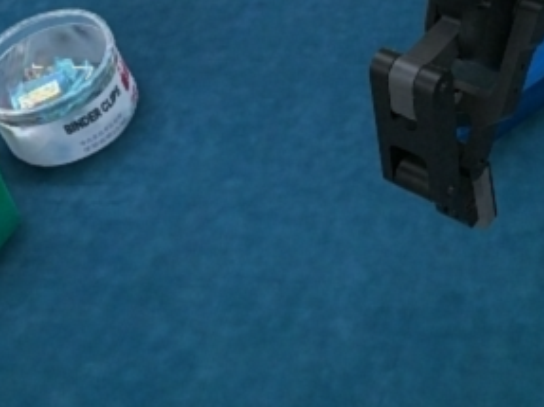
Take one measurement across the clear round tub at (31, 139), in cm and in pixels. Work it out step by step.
True size: about 10.1 cm
Opposite edges: (9, 149), (136, 85)
Size in pixels = sqrt((136 - 9)^2 + (149 - 85)^2) = 142 px
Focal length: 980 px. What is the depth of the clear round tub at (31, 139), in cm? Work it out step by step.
Distance = focal length * true size / size in pixels = 980 * 10.1 / 142 = 69.7 cm
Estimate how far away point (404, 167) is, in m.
0.343
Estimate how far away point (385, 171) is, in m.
0.346
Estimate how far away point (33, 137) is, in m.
0.683
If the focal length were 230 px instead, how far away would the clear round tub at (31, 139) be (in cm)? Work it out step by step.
Distance = focal length * true size / size in pixels = 230 * 10.1 / 142 = 16.4 cm
